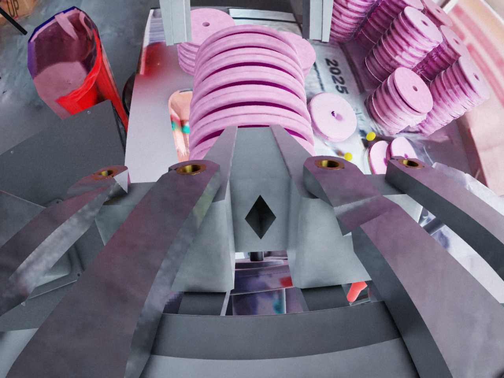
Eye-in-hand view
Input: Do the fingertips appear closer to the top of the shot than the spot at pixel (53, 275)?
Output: yes
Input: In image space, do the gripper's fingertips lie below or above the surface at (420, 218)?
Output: above
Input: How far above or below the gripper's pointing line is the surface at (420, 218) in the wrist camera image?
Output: 6.1cm down
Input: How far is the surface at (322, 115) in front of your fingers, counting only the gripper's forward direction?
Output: around 28.7cm
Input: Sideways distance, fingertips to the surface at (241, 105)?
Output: 0.6cm to the left
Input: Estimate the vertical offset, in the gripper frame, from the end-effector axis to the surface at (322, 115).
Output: 2.9cm down
